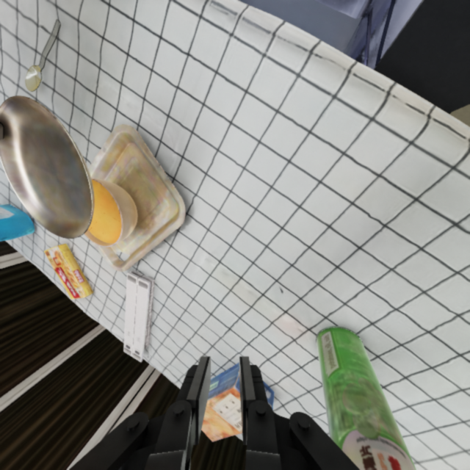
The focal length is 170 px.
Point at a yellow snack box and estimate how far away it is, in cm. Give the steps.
Pixel: (66, 275)
Opposite edges: (54, 246), (83, 297)
Size in pixels = √((83 − 54)² + (297 − 246)²) = 59 px
Physical size ≈ 14.6 cm
Distance from the camera = focal length × physical size ÷ size in pixels = 170 × 14.6 ÷ 59 = 42.1 cm
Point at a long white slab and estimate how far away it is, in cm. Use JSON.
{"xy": [137, 294], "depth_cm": 37.4}
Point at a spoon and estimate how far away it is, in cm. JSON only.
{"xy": [31, 82], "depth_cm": 30.7}
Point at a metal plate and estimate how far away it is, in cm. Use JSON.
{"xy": [57, 167], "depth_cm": 18.3}
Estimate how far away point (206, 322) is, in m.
0.35
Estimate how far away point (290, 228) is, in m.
0.24
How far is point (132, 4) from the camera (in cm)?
22.3
